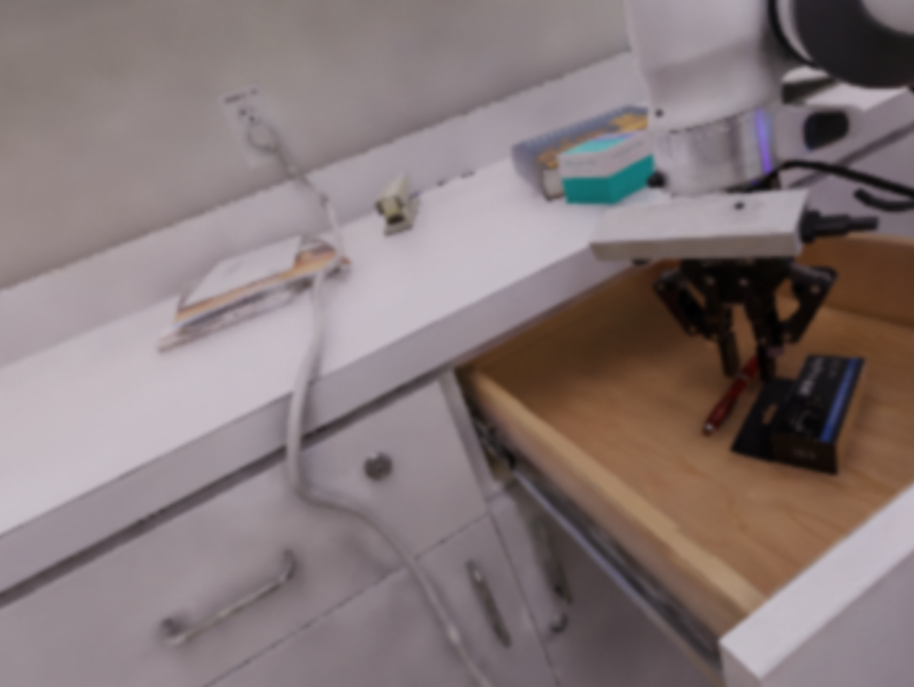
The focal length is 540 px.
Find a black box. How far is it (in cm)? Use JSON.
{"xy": [823, 406], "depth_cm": 40.2}
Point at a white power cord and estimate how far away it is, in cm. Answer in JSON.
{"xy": [304, 385], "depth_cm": 40.3}
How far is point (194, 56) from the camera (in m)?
0.834
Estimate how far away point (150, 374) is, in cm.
56.1
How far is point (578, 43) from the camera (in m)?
1.083
